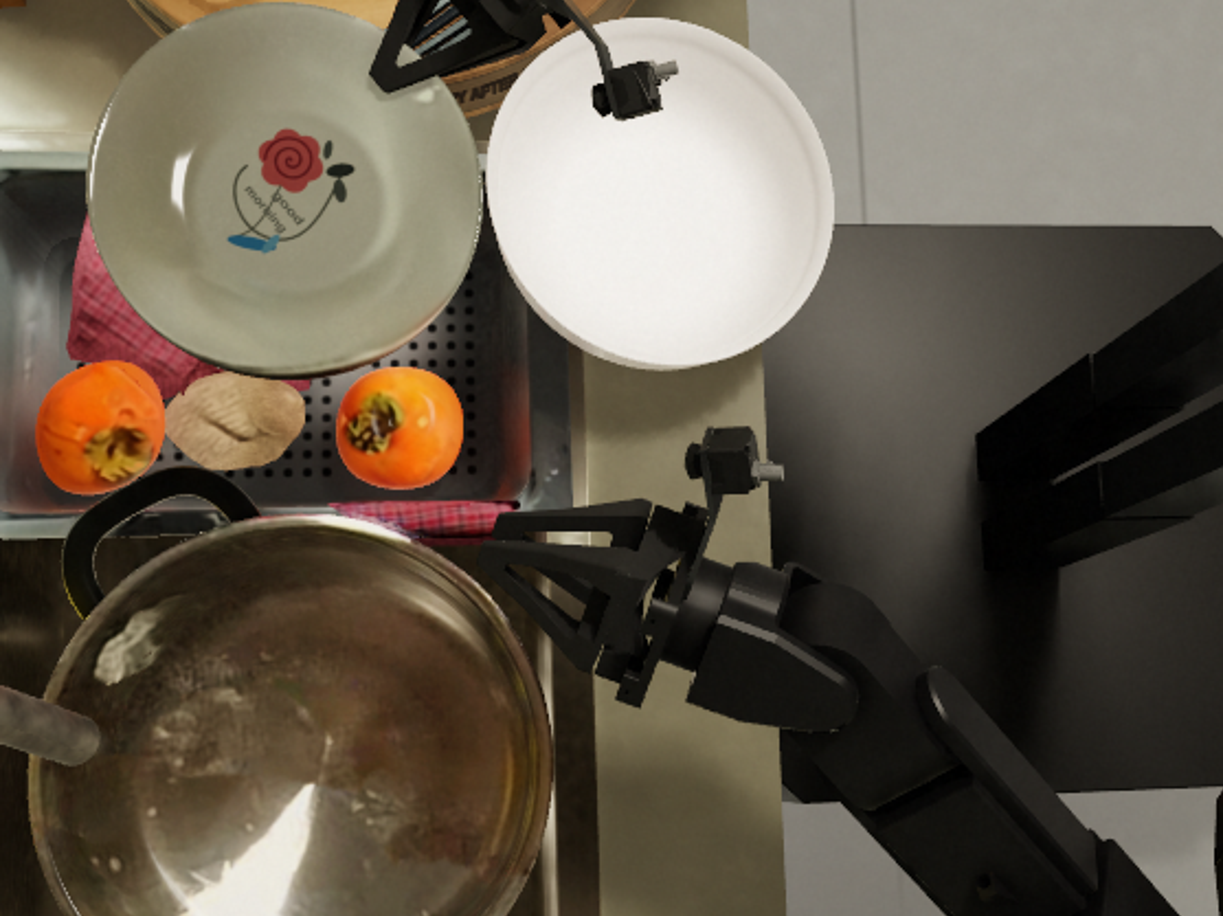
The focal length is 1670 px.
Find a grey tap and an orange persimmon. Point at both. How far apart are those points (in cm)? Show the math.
Grey tap: pixel (42, 732), depth ≈ 70.3 cm
Orange persimmon: pixel (108, 447), depth ≈ 104.5 cm
Difference across the image ≈ 16.0 cm
Depth difference = 104.5 − 70.3 = 34.2 cm
Total distance = √(difference across the image² + depth difference²) = √(16.0² + 34.2²) = 37.8 cm
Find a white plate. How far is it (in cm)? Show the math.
Position in the image: (229, 242)
Opposite edges: (86, 191), (482, 191)
Apparent span = 482 − 86 = 396 px
Real span ≈ 19.7 cm
Distance = focal length × real span / apparent span = 1670 × 19.7 / 396 = 83.1 cm
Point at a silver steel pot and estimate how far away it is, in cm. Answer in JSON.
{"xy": [273, 697], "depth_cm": 111.8}
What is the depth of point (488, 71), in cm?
101.5
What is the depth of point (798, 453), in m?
1.74
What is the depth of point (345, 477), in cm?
111.4
